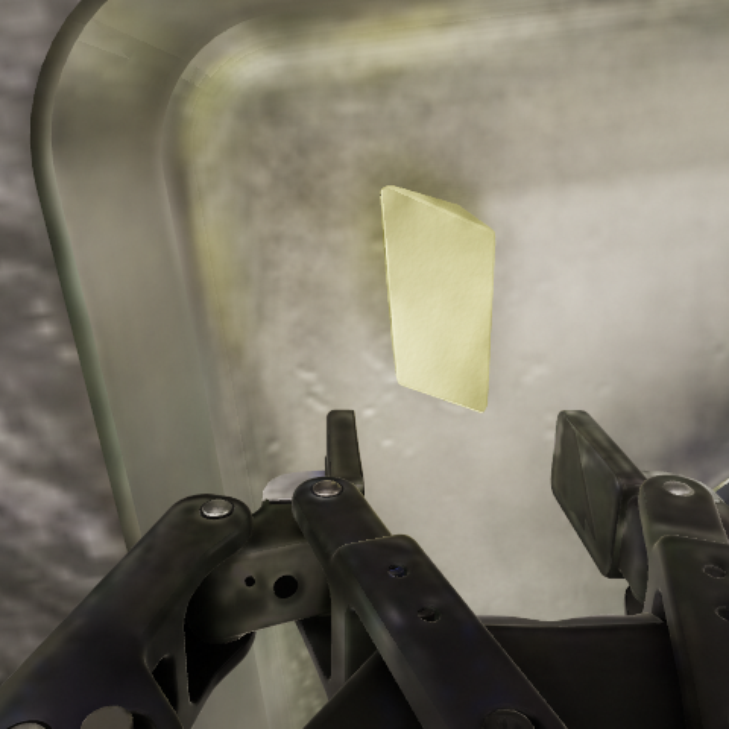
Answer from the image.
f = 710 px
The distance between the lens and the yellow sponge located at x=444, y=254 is 25.6 centimetres.
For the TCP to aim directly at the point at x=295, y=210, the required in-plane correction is 4.3 centimetres to the left and 3.7 centimetres up.
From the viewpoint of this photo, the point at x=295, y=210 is 29.0 centimetres away.
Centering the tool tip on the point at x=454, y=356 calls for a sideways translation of 1.7 centimetres to the right.
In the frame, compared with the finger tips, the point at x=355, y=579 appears lower.
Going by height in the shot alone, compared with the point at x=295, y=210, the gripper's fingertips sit lower.
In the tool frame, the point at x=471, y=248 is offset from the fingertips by 2.3 centimetres to the right, 2.8 centimetres up and 10.4 centimetres forward.
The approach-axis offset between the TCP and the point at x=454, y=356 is 9.6 centimetres.
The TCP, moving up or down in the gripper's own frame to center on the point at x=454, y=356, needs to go 1.1 centimetres down.
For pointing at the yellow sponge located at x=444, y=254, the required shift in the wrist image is up.
